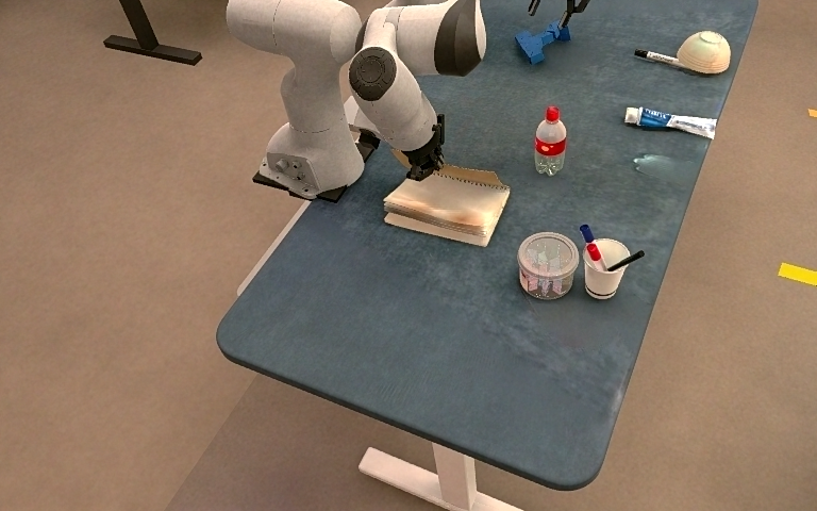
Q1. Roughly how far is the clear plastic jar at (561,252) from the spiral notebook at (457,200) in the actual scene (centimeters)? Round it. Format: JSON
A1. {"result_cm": 25}

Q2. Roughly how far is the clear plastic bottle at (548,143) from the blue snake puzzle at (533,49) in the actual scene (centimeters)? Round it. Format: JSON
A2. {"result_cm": 42}

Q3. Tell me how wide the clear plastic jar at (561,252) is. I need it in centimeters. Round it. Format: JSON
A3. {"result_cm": 10}

